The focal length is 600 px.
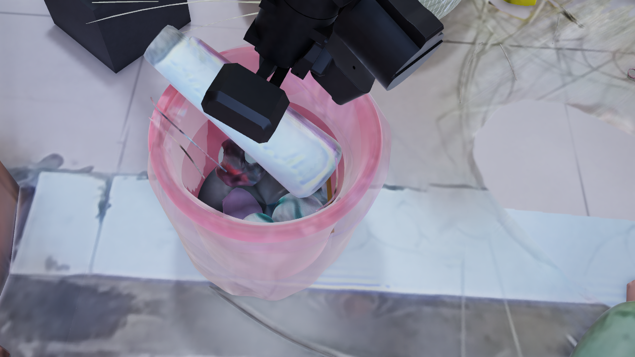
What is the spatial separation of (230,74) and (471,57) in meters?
0.511

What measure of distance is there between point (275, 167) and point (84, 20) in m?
0.366

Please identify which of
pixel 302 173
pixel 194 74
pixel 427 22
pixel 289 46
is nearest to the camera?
pixel 427 22

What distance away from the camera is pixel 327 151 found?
2.030 feet

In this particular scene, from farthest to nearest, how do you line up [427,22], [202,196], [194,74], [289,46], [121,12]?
[121,12] → [202,196] → [194,74] → [289,46] → [427,22]

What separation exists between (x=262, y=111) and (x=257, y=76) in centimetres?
3.4

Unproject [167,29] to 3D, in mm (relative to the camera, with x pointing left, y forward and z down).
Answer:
(139, 561, -139)

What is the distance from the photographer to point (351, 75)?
500 millimetres

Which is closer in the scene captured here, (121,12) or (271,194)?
(271,194)

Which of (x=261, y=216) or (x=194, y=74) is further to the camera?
(x=261, y=216)

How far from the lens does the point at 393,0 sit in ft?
1.331

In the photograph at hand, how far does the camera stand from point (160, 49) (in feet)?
1.827

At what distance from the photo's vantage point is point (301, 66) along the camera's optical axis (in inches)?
19.55

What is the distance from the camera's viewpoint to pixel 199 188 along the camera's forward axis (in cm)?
70.4

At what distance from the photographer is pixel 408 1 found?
408mm

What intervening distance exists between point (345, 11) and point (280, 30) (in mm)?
73

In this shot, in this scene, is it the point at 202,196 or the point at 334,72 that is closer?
the point at 334,72

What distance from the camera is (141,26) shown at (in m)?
0.820

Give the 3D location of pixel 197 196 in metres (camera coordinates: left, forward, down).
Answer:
(0.140, 0.700, 0.020)

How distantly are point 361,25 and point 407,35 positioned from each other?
33 millimetres

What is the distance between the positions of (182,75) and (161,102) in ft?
0.123

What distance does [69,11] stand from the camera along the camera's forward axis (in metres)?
0.801

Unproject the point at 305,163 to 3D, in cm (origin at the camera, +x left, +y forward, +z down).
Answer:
(1.2, 60.8, -1.5)
